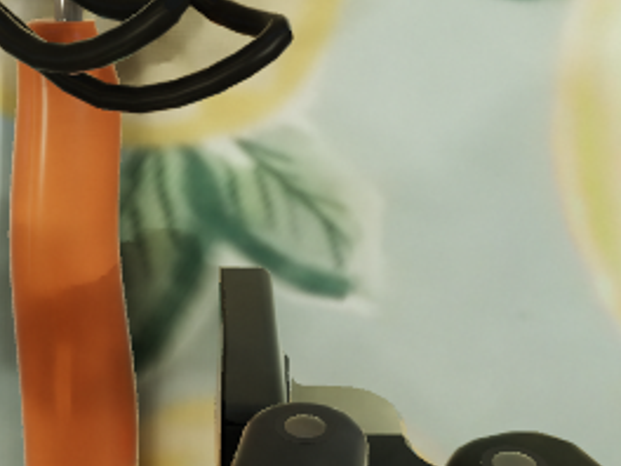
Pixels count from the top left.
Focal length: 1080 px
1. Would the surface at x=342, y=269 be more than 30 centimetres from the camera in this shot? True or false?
False
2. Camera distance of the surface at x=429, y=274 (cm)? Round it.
17 centimetres
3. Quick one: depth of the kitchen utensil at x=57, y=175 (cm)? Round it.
15 centimetres
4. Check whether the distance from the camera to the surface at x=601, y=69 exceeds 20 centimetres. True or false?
False
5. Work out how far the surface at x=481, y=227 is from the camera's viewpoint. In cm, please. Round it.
17 centimetres
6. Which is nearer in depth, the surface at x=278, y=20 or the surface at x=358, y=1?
The surface at x=278, y=20
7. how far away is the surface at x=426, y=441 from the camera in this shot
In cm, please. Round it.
18 centimetres
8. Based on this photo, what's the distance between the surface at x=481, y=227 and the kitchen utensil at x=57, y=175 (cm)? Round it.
6 centimetres
